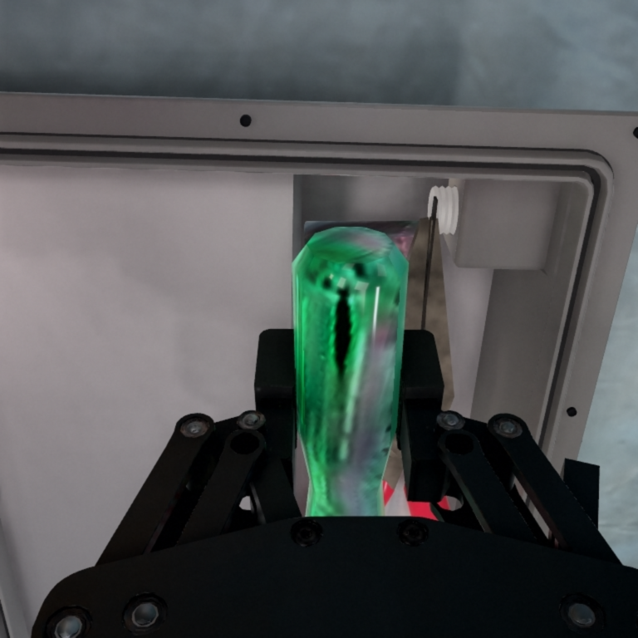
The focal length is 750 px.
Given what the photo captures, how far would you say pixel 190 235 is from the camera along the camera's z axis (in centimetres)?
16.9

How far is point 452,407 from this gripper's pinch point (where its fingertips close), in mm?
76

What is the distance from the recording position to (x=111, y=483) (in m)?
0.20

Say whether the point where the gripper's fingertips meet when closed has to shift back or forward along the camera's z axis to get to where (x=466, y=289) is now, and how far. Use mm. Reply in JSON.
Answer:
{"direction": "forward", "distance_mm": 46}

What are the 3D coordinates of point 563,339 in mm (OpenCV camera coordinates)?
(58, 5, 178)

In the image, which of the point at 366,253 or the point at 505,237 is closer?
the point at 366,253

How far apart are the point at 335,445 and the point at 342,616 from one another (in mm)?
47

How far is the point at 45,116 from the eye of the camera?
0.15 meters

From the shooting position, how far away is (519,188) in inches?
6.73

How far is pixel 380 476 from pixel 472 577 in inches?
1.99

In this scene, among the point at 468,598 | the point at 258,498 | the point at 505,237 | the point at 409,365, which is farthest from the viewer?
the point at 505,237

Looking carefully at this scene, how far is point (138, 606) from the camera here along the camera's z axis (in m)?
0.10

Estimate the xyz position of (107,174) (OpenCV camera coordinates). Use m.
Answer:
(-0.046, -0.031, 0.162)

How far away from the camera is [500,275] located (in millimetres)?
201

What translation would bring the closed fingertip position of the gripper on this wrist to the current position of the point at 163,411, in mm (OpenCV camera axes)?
(-46, 13, 32)

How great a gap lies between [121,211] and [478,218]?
0.08 metres

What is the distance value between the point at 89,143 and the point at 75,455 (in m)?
0.09

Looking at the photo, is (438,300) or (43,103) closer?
(43,103)

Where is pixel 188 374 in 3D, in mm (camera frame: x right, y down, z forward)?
(-33, 14, 188)

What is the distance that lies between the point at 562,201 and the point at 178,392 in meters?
0.10

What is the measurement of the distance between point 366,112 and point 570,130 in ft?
0.14

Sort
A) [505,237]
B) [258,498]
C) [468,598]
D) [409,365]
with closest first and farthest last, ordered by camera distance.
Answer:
[468,598] → [258,498] → [409,365] → [505,237]

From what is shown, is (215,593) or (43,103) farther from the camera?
(43,103)

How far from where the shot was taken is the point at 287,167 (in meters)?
0.15

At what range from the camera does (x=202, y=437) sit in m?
0.13

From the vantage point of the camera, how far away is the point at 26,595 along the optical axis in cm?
22.7

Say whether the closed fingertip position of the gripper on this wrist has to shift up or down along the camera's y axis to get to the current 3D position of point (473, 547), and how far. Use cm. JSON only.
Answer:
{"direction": "down", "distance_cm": 2.3}
